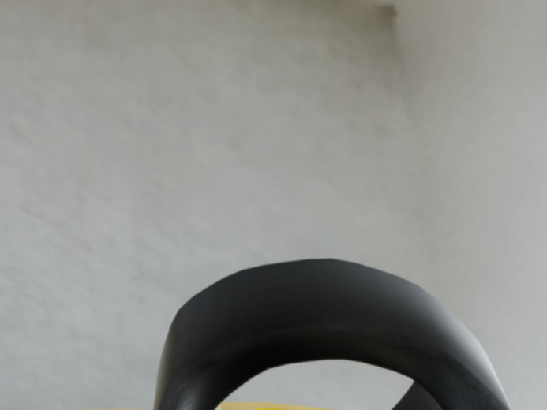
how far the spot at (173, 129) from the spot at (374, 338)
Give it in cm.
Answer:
7.8 cm
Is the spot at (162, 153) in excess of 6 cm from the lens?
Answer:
yes
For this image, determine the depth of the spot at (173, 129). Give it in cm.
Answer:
13.8 cm
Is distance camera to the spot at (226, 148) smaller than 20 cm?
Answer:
yes
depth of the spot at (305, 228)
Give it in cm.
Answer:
15.3 cm
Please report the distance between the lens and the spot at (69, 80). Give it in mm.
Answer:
130 mm
